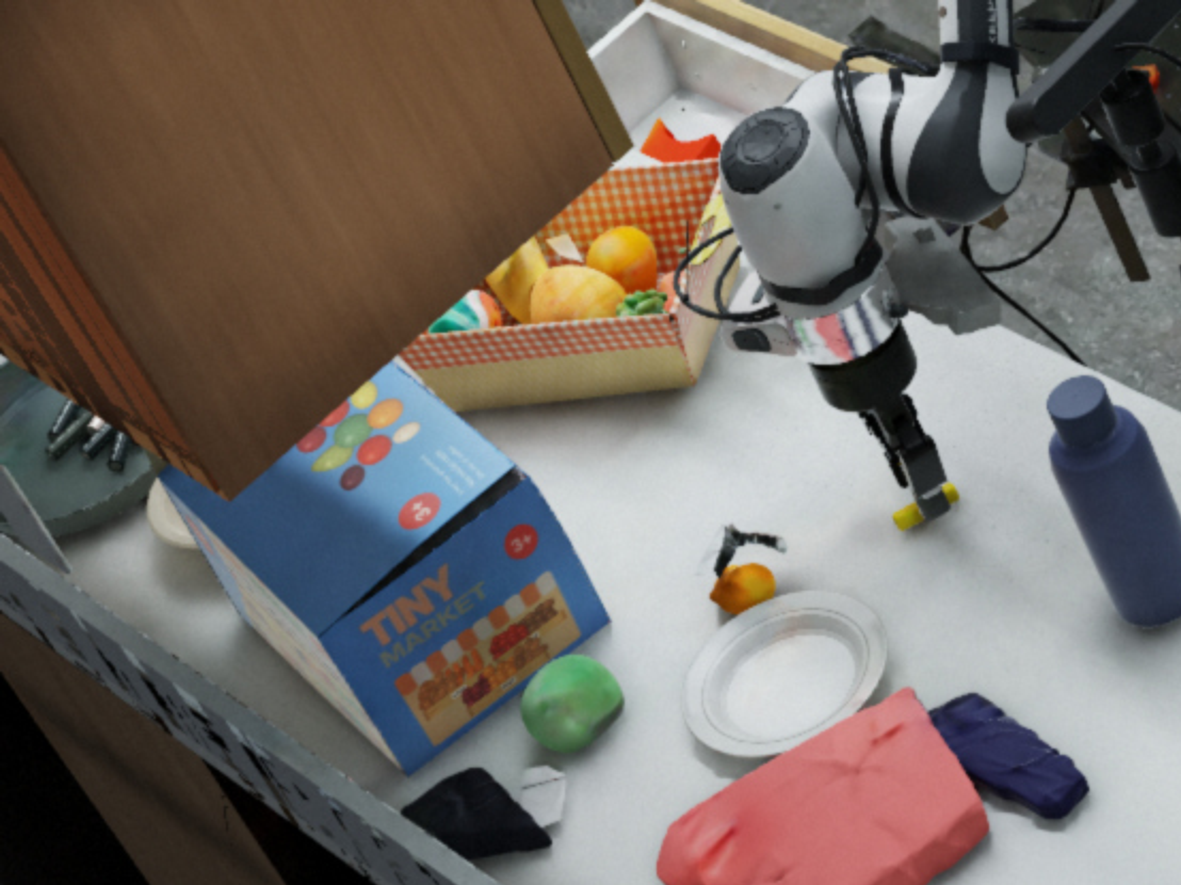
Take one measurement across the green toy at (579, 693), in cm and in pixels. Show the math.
Real span ≈ 7.5 cm
Edge pixels: (535, 738), (606, 667)
Span in the image = sqrt((606 - 535)^2 + (738 - 667)^2) = 100 px
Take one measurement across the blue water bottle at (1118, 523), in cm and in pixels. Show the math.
Real span ≈ 6.9 cm
Edge pixels: (1083, 539), (1174, 500)
Span in the image = sqrt((1174 - 1083)^2 + (539 - 500)^2) = 99 px
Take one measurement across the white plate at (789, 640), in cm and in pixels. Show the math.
Real span ≈ 16.0 cm
Edge pixels: (686, 725), (877, 618)
Span in the image = sqrt((877 - 686)^2 + (725 - 618)^2) = 219 px
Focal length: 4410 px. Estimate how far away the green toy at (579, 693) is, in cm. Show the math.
Distance from the camera = focal length * real span / span in the image = 4410 * 7.5 / 100 = 330.8 cm
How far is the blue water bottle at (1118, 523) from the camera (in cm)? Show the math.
Distance from the camera = focal length * real span / span in the image = 4410 * 6.9 / 99 = 307.4 cm
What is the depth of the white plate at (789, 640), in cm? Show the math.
Distance from the camera = focal length * real span / span in the image = 4410 * 16.0 / 219 = 322.2 cm
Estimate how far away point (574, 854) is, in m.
3.176
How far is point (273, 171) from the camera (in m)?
2.714
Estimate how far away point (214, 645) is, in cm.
349.0
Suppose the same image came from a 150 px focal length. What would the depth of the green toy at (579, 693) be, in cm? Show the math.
Distance from the camera = focal length * real span / span in the image = 150 * 7.5 / 100 = 11.2 cm
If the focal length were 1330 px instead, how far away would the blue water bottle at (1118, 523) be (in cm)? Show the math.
Distance from the camera = focal length * real span / span in the image = 1330 * 6.9 / 99 = 92.7 cm
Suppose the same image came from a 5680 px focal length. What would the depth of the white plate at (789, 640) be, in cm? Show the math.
Distance from the camera = focal length * real span / span in the image = 5680 * 16.0 / 219 = 415.0 cm
